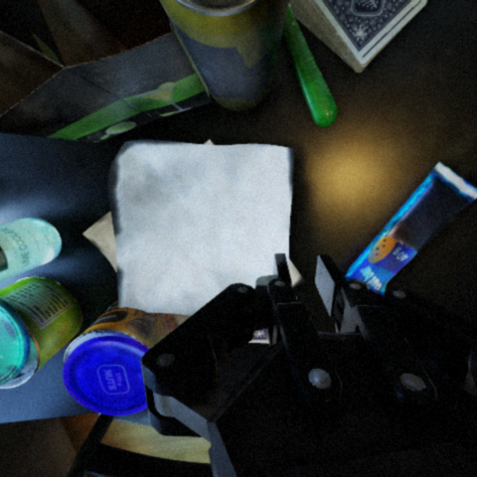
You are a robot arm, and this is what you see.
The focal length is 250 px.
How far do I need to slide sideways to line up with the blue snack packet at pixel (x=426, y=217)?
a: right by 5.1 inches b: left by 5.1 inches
a
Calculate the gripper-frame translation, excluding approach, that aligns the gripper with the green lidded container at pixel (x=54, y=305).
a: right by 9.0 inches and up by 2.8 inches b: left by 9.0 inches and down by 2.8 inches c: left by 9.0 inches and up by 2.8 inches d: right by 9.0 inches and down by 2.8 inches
b
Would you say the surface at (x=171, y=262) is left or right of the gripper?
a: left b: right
a
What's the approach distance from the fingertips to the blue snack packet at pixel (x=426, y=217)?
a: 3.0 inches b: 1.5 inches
a
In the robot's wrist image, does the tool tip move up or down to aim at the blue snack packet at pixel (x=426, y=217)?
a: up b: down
a
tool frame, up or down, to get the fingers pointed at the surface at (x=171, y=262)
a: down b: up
a
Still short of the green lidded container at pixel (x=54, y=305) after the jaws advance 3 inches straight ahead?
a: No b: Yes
a
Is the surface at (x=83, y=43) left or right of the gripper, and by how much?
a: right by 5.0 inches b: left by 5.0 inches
b
